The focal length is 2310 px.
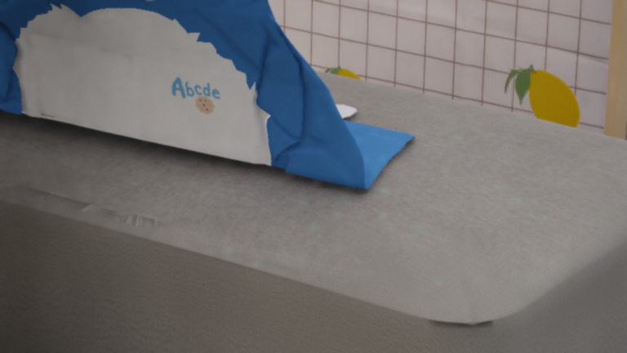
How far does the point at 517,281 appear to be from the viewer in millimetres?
2288

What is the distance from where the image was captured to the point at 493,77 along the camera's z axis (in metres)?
3.27

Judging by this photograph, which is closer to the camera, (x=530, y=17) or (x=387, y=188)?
(x=387, y=188)

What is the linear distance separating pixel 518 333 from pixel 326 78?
0.61 m

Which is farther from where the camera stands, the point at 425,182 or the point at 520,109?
the point at 520,109

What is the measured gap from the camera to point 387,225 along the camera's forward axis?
2.36 m

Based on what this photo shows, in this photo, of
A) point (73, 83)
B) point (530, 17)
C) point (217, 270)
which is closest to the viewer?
point (217, 270)

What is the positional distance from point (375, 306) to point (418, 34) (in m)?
1.10

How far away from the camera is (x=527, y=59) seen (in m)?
3.23

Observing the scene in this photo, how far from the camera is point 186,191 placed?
96.67 inches

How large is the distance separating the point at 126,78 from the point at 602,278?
55.4 centimetres

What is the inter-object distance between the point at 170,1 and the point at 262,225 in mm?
252

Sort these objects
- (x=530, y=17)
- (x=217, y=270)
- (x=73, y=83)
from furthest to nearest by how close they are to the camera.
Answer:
(x=530, y=17) > (x=73, y=83) > (x=217, y=270)

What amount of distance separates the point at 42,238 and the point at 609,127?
98.3 centimetres

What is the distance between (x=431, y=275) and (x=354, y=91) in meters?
0.49

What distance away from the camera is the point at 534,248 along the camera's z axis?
2344 millimetres

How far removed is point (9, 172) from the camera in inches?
99.87

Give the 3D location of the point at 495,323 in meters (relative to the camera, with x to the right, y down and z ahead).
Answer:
(0.176, 0.142, 2.240)

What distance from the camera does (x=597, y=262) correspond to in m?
2.38

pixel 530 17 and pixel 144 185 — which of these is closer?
pixel 144 185

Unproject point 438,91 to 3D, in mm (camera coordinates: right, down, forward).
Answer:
(180, -123, 3325)

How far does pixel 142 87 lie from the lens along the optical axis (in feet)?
8.17

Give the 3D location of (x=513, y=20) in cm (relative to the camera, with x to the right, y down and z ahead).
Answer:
(27.9, -21.8, 322.2)
